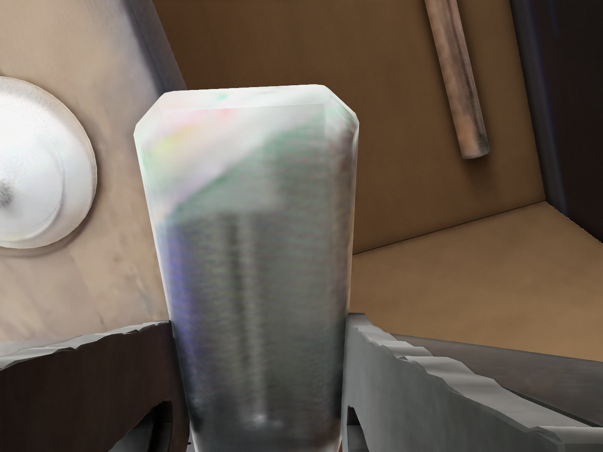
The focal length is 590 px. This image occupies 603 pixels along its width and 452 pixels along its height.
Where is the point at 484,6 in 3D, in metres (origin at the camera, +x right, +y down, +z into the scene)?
(0.070, -0.084, 0.226)

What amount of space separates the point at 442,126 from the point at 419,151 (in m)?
0.013

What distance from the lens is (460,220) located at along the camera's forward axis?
25.4 cm

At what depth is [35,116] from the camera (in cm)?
9.6

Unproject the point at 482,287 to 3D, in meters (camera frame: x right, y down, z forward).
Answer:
(0.061, 0.021, 0.199)

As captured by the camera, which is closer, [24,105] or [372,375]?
[372,375]

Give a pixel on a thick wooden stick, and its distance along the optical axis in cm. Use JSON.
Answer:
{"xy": [453, 67], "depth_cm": 22.2}

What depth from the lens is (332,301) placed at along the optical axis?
0.068m

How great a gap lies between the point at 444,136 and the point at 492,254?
0.053 m

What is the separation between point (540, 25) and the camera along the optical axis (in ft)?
0.664

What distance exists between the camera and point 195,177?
0.056 metres

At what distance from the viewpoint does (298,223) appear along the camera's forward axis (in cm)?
6.0

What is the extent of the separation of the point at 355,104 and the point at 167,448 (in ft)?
0.616

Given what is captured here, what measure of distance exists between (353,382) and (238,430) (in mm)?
24

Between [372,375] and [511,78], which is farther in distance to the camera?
[511,78]

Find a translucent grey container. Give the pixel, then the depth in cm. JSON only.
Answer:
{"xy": [205, 161], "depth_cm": 5.5}

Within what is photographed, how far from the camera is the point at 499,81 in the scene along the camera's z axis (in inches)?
9.24

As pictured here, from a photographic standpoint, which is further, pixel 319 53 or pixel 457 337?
pixel 319 53

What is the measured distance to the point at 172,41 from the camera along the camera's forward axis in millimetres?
230
